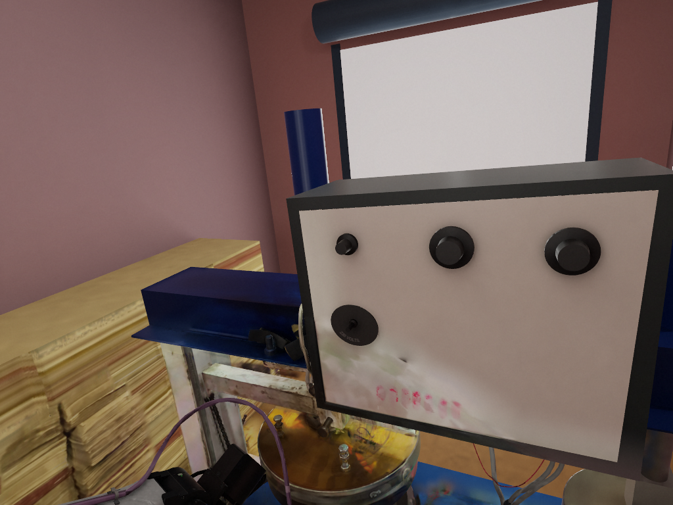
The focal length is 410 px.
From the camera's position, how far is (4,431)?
1.366 metres

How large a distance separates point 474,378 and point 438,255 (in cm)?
14.6

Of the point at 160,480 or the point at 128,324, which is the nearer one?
the point at 160,480

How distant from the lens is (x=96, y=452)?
1.586 m

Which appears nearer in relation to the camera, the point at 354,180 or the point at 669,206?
the point at 669,206

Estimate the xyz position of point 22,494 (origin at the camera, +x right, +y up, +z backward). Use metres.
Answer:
(-1.098, -0.845, -1.426)

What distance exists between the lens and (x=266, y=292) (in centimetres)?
72.9

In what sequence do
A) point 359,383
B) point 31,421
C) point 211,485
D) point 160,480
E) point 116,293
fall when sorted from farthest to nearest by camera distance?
point 116,293 → point 31,421 → point 211,485 → point 160,480 → point 359,383

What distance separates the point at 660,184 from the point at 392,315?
0.843 feet

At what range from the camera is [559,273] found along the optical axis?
1.173 ft

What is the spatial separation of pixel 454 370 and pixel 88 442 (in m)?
1.664

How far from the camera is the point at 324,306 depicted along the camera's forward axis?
0.475 m

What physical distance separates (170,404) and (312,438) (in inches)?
57.07

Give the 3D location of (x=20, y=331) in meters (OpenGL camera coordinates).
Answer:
(-1.209, -0.302, -1.557)

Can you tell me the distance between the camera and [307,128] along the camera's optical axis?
0.606 m

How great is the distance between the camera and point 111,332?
164.9 cm

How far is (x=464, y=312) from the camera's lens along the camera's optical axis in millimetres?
405
